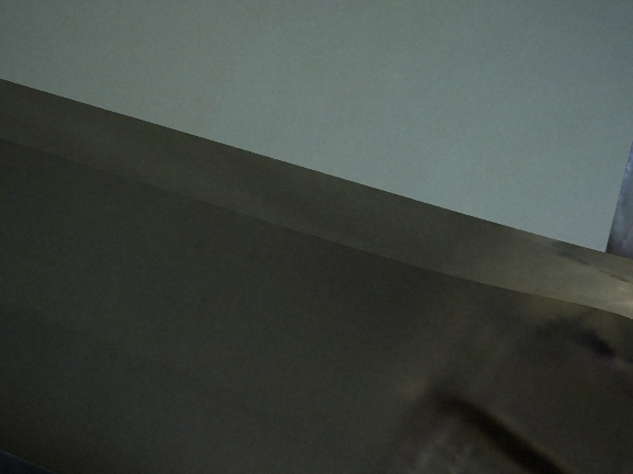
How far is pixel [424, 217] located from pixel [553, 469] in centimeters? 12.4 cm.
Pick the nearer of pixel [586, 385] and pixel [515, 238]. Pixel [586, 385].
Find the depth of pixel [166, 267]. Report lengths in centimeters. 45.4 cm.
